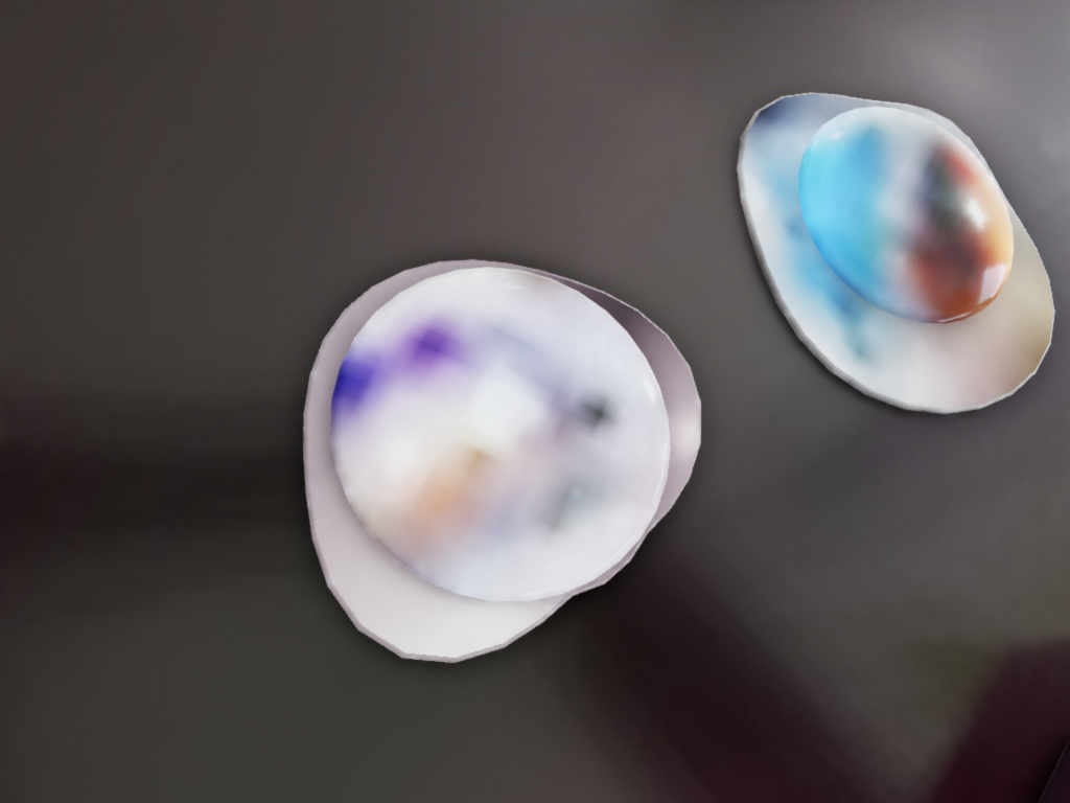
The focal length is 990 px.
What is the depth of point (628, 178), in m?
0.172
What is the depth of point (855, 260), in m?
0.175
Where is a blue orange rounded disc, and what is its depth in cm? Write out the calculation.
Pixel: (921, 280)
Edges: (800, 94), (983, 407)
Size in pixels = √((983 - 800)² + (407 - 94)²) = 363 px
True size ≈ 6.7 cm
Depth = focal length × true size / size in pixels = 990 × 6.7 / 363 = 18.3 cm
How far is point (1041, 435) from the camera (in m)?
0.177
